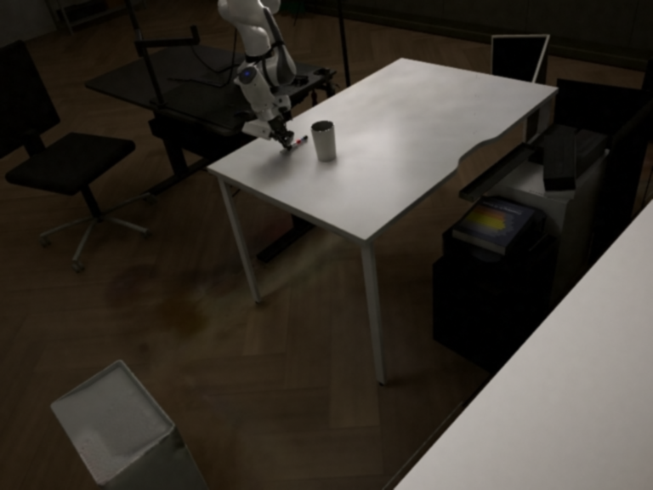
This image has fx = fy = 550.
| the pale grey box at (115,441) to pixel (215,412) dist | 0.7m. |
| the dark blue book at (495,229) camera depth | 1.9m. |
| range to the pale grey box at (115,441) | 1.5m. |
| the white mug at (323,139) camera depth | 1.9m. |
| pixel (155,361) vs pixel (273,197) closest | Pixel (273,197). |
| viewer distance to the black box at (563,164) | 1.9m. |
| camera-to-pixel (346,94) distance | 2.5m. |
